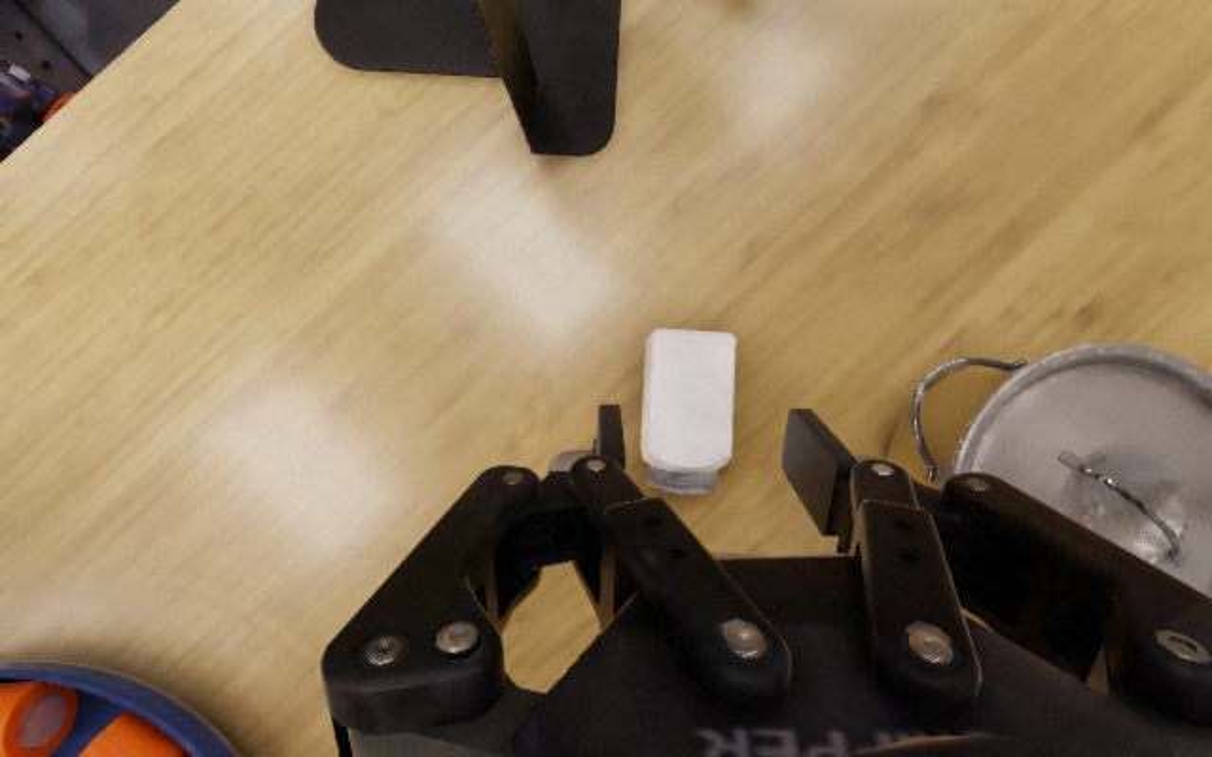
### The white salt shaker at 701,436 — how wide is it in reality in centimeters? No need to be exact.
4 centimeters

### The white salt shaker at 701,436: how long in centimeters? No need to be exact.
6 centimeters

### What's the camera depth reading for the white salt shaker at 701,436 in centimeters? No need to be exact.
22 centimeters

